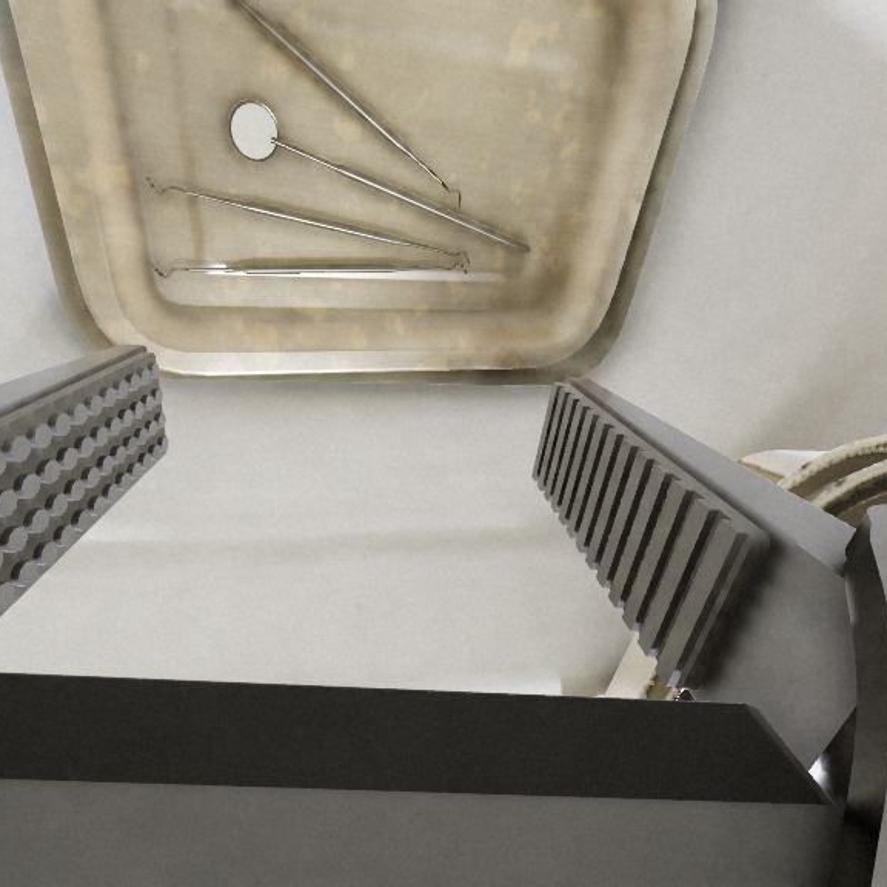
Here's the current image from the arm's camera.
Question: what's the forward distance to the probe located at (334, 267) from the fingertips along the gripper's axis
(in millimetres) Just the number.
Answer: 136

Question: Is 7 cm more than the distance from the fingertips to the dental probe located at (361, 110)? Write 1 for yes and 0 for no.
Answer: 0

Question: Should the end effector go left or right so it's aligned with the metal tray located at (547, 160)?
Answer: right

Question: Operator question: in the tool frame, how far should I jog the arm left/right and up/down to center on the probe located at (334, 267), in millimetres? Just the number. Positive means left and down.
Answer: (+17, -22)

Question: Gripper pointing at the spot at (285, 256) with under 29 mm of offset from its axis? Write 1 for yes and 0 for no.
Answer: 0

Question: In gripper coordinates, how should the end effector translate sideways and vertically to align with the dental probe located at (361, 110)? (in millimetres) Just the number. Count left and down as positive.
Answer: (+3, -84)

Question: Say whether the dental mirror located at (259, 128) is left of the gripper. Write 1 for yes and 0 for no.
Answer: 1

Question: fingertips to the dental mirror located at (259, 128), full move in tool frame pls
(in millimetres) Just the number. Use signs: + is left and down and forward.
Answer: (+44, -76, +124)

